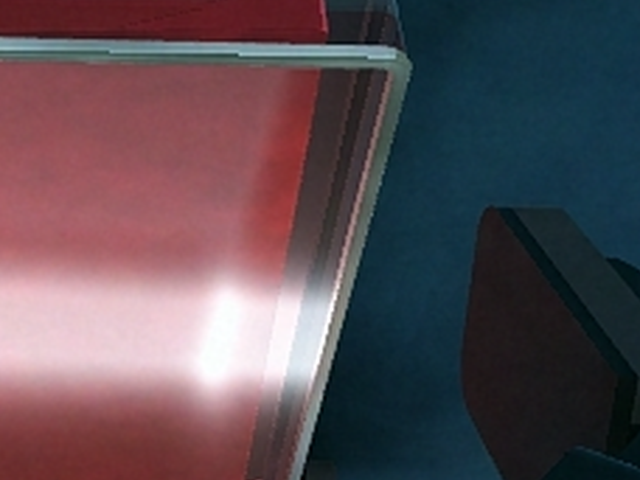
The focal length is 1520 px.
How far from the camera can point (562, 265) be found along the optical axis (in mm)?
137

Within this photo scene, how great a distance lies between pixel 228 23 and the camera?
14.9cm

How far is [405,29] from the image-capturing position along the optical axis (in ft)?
0.55

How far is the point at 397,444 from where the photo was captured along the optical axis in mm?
247

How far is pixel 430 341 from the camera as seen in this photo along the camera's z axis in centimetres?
22.1

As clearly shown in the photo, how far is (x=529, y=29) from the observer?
0.553ft

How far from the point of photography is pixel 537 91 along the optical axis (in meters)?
0.18

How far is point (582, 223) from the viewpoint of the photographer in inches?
7.88

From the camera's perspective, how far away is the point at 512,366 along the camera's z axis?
14.3cm
